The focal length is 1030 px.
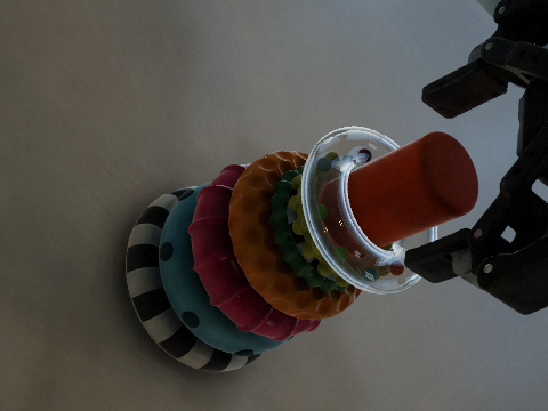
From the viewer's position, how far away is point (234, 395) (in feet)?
1.91

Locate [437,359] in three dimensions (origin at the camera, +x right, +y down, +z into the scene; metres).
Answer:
(0.113, 0.106, 0.708)

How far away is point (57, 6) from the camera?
0.59 metres

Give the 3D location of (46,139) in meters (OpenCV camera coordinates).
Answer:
(-0.122, -0.035, 0.554)

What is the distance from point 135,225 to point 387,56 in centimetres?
30.1

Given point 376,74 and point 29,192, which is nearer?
point 29,192

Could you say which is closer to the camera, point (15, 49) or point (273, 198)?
point (273, 198)

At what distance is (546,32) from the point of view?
1.561ft

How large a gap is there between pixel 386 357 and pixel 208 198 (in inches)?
8.48

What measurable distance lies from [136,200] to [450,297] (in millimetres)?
268

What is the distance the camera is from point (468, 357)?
0.73 meters

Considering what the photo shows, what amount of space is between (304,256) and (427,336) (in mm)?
247

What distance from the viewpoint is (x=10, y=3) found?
0.57m

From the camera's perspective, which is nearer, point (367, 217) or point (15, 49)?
point (367, 217)

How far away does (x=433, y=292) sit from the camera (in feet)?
2.39

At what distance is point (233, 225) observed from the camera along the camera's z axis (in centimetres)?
50.0

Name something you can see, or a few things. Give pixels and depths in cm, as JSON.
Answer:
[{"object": "orange ring", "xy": [293, 290], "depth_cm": 49.6}, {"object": "green ring", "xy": [306, 270], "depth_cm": 49.2}]

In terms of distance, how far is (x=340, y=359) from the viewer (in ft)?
2.12
